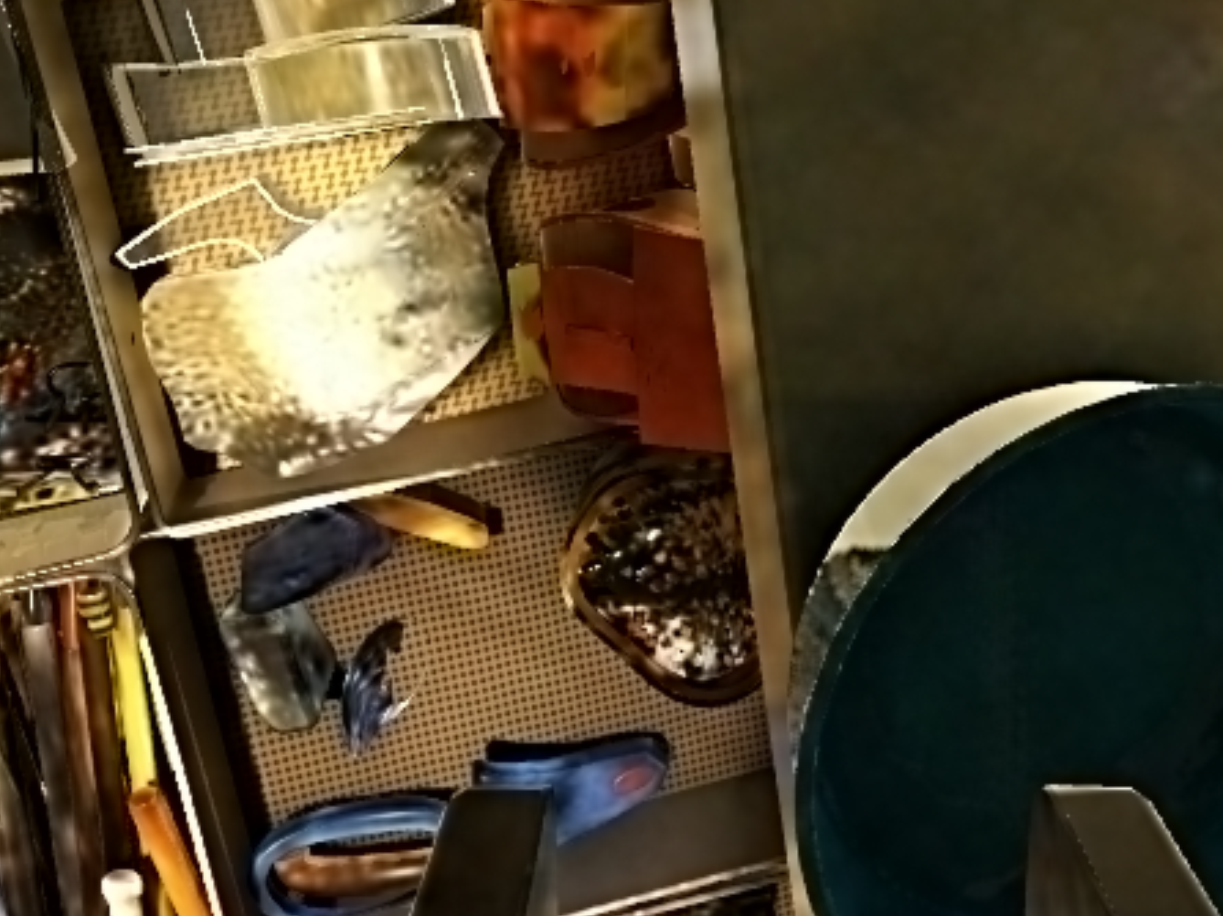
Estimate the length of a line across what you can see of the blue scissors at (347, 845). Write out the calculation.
Real span ≈ 3.8 cm
Opposite edges: (335, 806), (368, 915)
Span in the image = √((368 - 335)² + (915 - 806)²) = 114 px
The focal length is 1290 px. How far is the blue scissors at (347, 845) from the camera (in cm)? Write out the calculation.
Distance = focal length × real span / span in the image = 1290 × 3.8 / 114 = 43.0 cm
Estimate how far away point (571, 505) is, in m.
0.426
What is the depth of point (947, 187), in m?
0.220
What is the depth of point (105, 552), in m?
0.348
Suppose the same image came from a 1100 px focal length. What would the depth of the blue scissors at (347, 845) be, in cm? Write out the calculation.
Distance = focal length × real span / span in the image = 1100 × 3.8 / 114 = 36.7 cm
